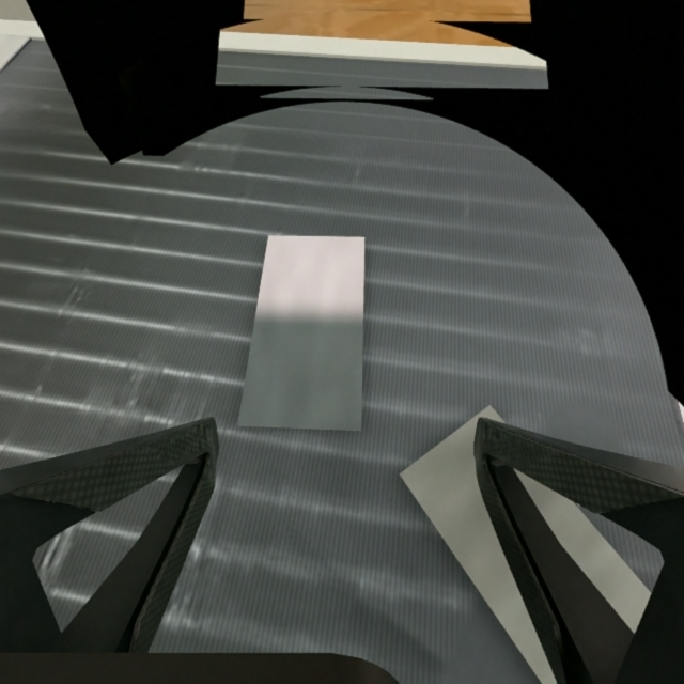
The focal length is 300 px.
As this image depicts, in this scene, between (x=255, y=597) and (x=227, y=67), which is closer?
(x=255, y=597)

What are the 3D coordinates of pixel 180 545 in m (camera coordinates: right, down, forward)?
(-0.041, 0.052, 0.077)

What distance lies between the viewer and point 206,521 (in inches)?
4.80

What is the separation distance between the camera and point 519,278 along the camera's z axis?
161 millimetres

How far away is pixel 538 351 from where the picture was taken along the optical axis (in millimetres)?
145

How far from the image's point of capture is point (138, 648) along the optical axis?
63 millimetres

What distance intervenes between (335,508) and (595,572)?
97mm

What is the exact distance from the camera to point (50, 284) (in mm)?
166

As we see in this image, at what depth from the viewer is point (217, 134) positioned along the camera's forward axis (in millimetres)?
209

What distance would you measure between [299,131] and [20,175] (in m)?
0.185

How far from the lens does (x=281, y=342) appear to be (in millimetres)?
146

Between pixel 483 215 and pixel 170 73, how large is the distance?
0.197m

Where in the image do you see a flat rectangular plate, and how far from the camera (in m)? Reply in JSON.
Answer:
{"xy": [315, 294], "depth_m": 0.156}

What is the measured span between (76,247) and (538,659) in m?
0.282

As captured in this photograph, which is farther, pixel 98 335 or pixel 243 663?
pixel 98 335

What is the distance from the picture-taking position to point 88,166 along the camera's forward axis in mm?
200

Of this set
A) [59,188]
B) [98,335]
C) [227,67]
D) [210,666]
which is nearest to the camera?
[210,666]

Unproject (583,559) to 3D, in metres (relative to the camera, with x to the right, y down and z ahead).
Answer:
(0.089, 0.080, 0.111)
